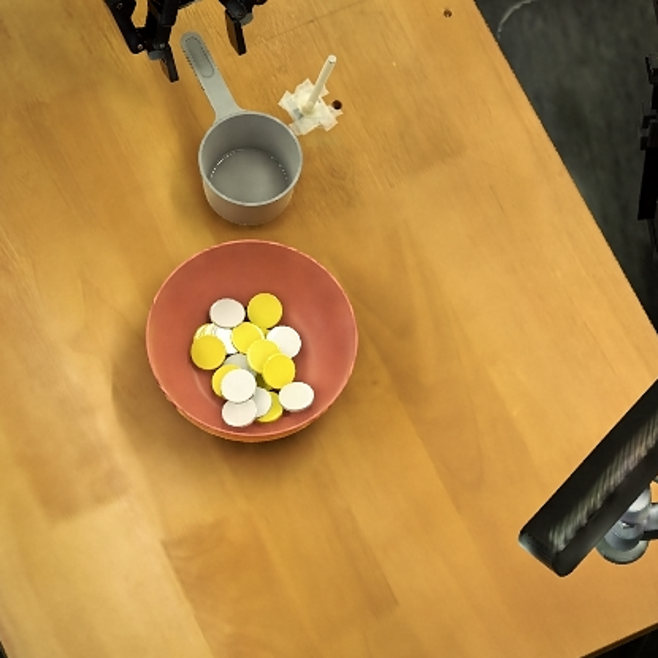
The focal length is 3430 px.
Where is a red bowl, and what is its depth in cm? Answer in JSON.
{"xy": [232, 268], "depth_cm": 281.3}
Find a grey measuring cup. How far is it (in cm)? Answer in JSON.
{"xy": [271, 159], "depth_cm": 288.5}
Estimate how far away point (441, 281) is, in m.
2.86
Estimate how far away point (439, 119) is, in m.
2.92
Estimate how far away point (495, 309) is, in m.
2.86
